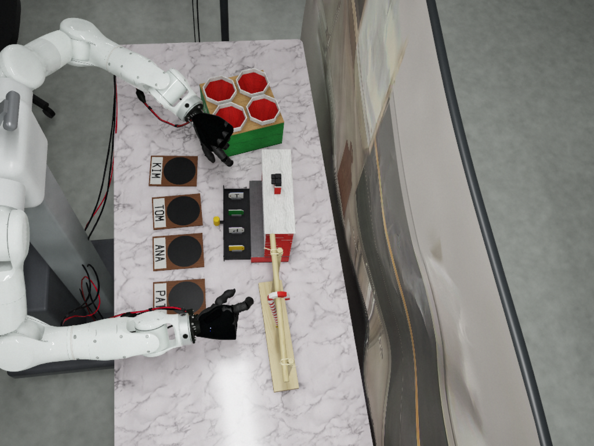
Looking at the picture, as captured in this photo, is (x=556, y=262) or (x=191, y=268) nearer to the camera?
(x=191, y=268)

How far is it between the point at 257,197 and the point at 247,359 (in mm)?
512

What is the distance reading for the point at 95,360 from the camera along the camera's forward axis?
7.462ft

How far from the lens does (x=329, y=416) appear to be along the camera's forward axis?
5.506 feet

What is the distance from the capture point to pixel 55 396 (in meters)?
2.34

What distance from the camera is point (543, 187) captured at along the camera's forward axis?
295.1 centimetres

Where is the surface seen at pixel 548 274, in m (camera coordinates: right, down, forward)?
(1.168, 0.238, 2.747)

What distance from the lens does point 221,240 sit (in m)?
1.88

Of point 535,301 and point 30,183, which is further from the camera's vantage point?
point 535,301

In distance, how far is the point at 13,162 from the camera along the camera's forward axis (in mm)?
1294

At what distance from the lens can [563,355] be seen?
2.58 meters

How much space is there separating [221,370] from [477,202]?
113.0cm

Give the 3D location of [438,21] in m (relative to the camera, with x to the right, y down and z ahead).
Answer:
(0.223, -0.317, 0.930)

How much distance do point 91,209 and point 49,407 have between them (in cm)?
87.4

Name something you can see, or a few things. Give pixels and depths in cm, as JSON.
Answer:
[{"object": "ana mat", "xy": [191, 252], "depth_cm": 185.2}, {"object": "tom mat", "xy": [170, 213], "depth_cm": 190.3}, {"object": "hat", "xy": [218, 95], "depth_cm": 202.4}, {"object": "wooden rack", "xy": [282, 343], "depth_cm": 138.7}, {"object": "white lid", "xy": [273, 183], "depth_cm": 165.1}, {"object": "kim mat", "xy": [169, 168], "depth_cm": 197.4}]

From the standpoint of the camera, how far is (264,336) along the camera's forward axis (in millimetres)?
1761

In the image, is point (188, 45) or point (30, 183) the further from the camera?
point (188, 45)

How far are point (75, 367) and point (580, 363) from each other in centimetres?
211.0
